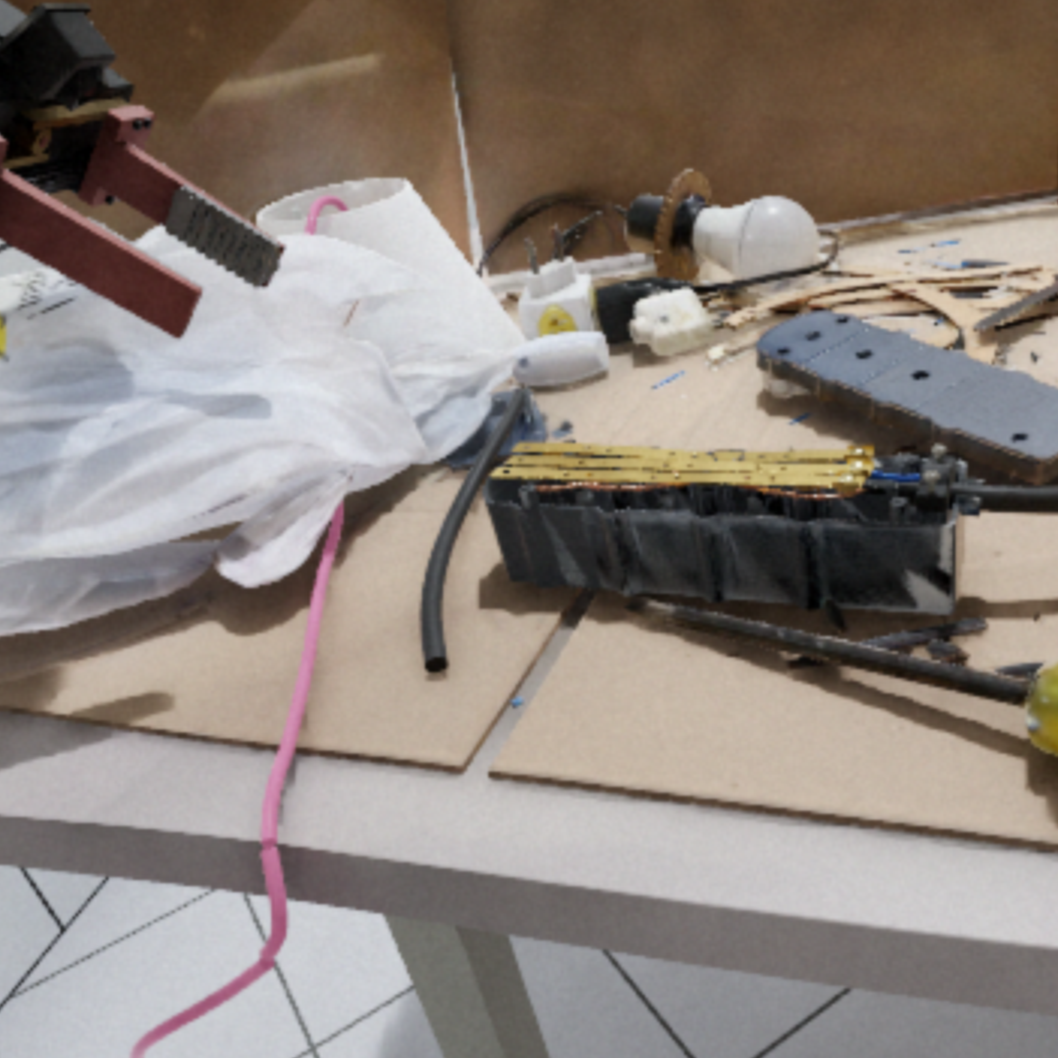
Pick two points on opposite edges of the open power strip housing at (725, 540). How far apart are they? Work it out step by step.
Actual size ≈ 16.7 cm
Edge pixels: (494, 535), (963, 547)
Size in pixels = √((963 − 494)² + (547 − 535)²) = 469 px
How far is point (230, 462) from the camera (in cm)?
41.3
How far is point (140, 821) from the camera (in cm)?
32.6
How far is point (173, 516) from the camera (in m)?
0.40
